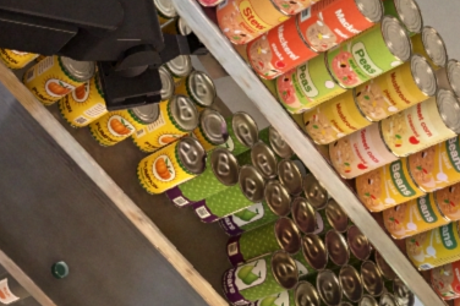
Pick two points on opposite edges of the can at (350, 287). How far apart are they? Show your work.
Real size ≈ 5.6 cm
Edges: (343, 265), (355, 302)
Apparent size = √((355 − 343)² + (302 − 265)²) = 39 px
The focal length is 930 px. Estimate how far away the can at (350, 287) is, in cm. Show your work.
Distance from the camera = focal length × real size ÷ apparent size = 930 × 5.6 ÷ 39 = 133.5 cm
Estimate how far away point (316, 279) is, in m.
1.331
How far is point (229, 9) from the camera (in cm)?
101.1
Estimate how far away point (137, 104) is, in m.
1.102
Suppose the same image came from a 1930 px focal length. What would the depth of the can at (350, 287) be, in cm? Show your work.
Distance from the camera = focal length × real size ÷ apparent size = 1930 × 5.6 ÷ 39 = 277.1 cm
